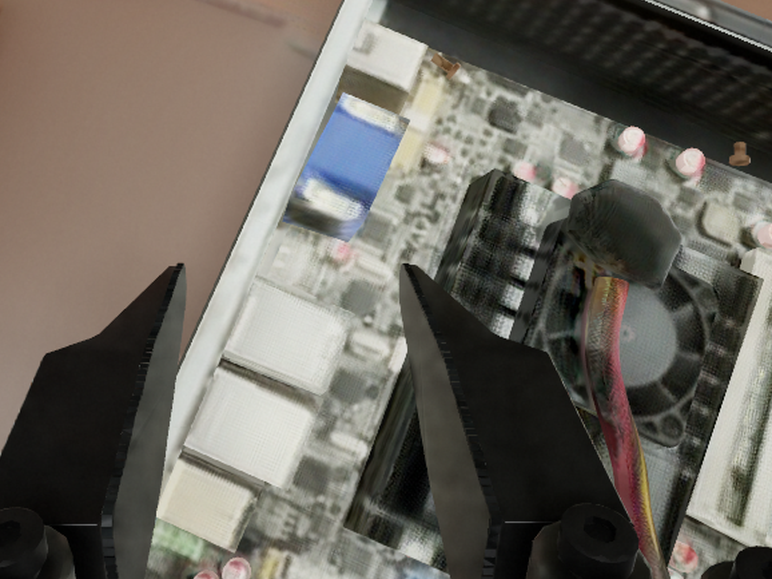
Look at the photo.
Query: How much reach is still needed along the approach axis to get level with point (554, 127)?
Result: About 11.0 cm
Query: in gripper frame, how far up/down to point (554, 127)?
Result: 1.5 cm down
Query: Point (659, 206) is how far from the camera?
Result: About 18.7 cm
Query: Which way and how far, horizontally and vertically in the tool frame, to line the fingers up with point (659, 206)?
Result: 8.6 cm right and 1.4 cm down
